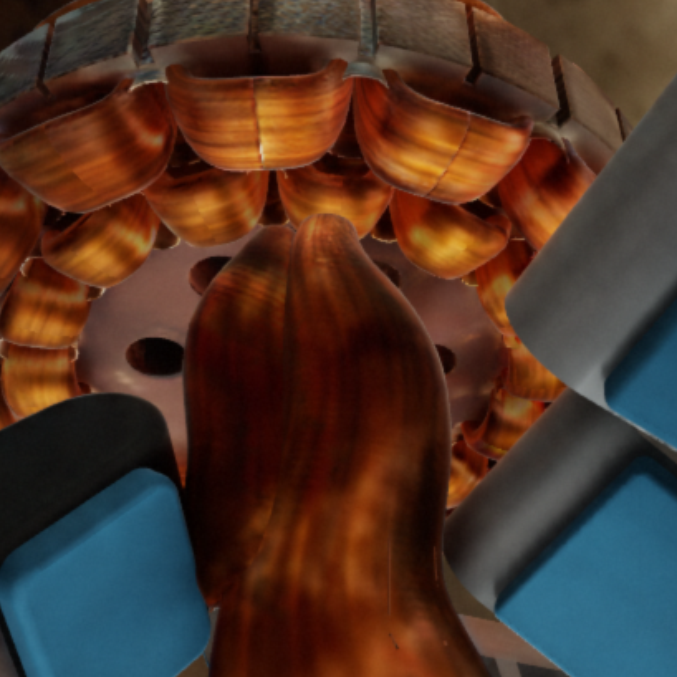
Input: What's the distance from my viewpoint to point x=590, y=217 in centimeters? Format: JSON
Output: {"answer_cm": 8.2}
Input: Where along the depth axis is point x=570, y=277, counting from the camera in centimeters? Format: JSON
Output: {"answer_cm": 8.3}
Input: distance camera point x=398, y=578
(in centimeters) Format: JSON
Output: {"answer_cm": 10.5}
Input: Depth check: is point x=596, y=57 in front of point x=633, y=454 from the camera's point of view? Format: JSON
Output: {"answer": false}
